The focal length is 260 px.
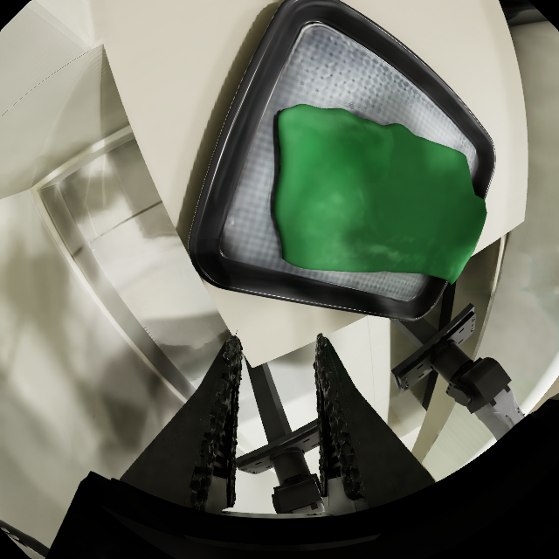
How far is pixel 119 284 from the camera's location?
1.733 ft

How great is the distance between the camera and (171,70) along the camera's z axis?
11.0 centimetres

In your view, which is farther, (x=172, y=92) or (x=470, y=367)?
(x=470, y=367)

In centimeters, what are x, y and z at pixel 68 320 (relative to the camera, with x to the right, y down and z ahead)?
(-36.8, 7.2, 34.0)

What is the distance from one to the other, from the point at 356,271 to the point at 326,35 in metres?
0.181

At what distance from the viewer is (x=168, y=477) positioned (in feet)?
0.152

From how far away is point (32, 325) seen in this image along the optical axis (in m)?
0.250

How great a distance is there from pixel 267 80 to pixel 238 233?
0.101m

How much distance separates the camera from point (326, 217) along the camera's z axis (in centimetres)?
17.1

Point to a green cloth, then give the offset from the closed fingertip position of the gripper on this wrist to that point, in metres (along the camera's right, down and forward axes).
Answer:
[375,173], offset (0.069, -0.104, 0.052)

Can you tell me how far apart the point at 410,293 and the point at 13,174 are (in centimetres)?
50.7

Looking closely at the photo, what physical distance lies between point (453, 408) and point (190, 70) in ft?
3.541

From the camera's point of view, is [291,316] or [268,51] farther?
[291,316]

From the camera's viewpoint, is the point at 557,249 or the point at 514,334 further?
the point at 514,334

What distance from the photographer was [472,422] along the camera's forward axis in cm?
61.1

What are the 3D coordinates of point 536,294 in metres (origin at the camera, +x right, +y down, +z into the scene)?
(0.487, 0.029, 0.313)

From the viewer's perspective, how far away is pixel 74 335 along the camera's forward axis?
1.123 feet

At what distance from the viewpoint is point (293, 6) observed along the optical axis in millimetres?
91
